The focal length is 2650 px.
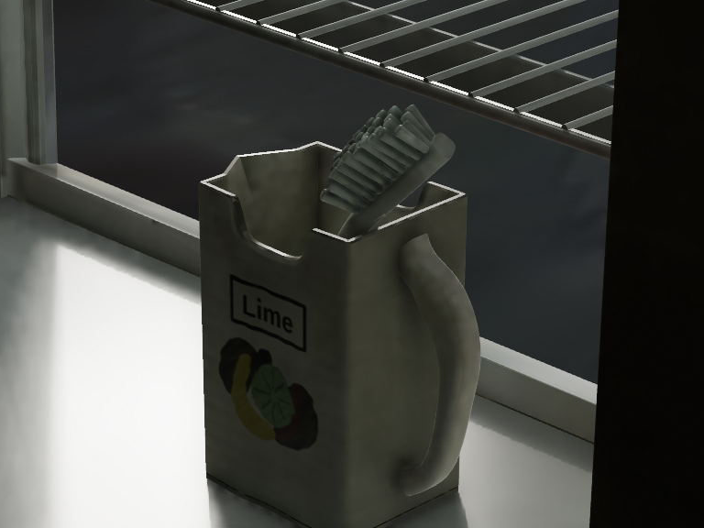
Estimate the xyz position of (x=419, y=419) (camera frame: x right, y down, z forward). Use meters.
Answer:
(0.036, 0.083, 1.410)

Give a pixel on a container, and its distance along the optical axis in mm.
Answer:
[350,426], 1371 mm

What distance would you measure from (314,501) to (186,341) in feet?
0.828

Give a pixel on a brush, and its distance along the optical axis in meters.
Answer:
[362,190], 1.320 meters

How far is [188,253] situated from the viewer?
1.717m

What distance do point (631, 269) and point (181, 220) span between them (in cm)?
90.0

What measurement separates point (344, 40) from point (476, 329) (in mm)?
207

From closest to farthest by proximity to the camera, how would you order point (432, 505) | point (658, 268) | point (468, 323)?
point (658, 268) → point (468, 323) → point (432, 505)

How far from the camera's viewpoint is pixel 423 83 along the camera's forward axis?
1101 millimetres

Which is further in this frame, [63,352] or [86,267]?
[86,267]

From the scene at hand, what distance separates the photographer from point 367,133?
1.305 meters

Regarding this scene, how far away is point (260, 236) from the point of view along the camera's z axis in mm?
1440

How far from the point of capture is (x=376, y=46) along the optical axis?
3.914 ft

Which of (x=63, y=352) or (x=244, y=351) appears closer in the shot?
(x=244, y=351)

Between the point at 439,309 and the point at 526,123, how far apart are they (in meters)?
0.295

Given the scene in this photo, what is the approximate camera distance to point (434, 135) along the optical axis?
1.304 m

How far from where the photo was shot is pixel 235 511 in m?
1.434

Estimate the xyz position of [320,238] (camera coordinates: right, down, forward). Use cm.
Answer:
(-1.6, -1.3, 133.7)

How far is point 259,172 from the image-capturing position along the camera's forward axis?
4.717 ft
